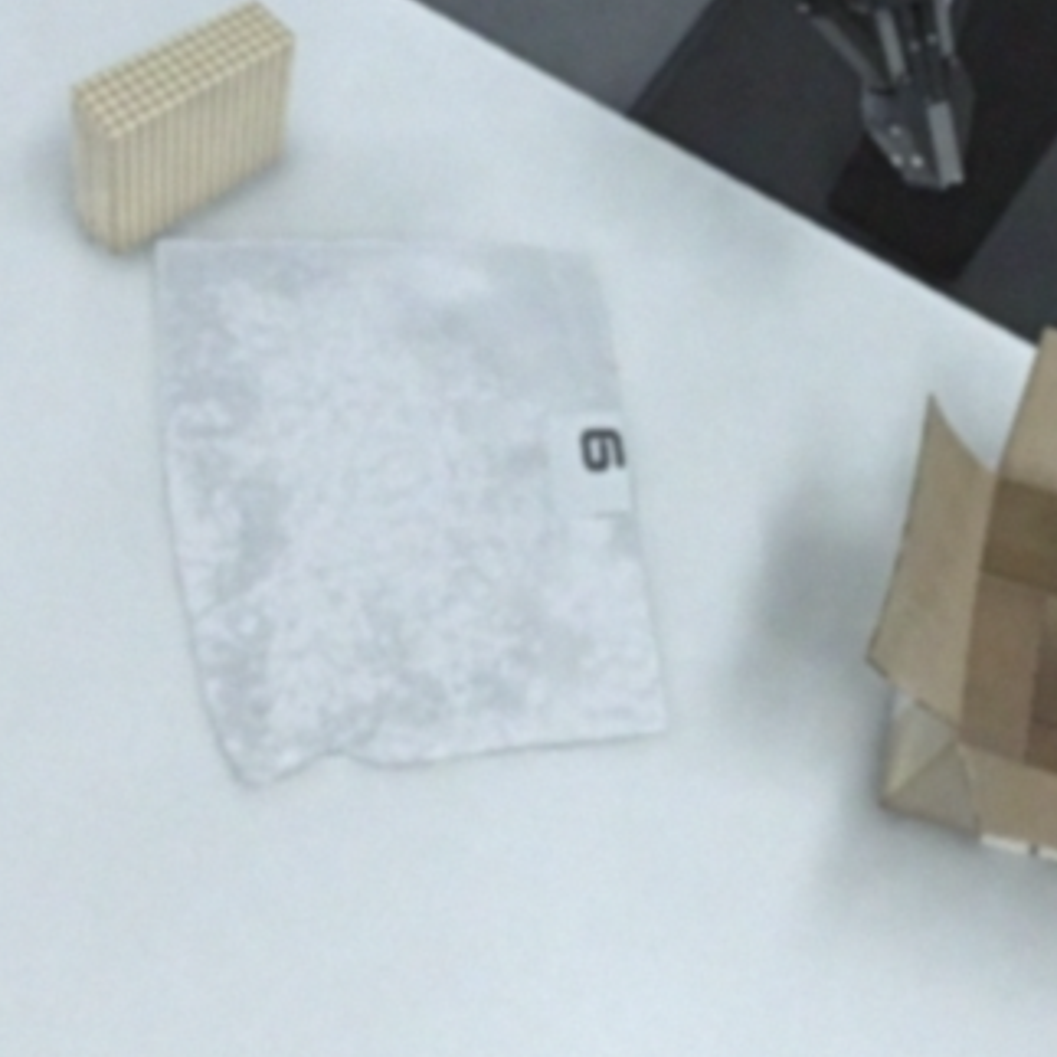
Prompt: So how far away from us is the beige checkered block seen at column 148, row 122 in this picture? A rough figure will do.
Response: 0.81 metres.

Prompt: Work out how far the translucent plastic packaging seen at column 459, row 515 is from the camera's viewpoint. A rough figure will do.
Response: 0.87 metres.

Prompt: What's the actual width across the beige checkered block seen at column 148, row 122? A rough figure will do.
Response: 0.11 metres.

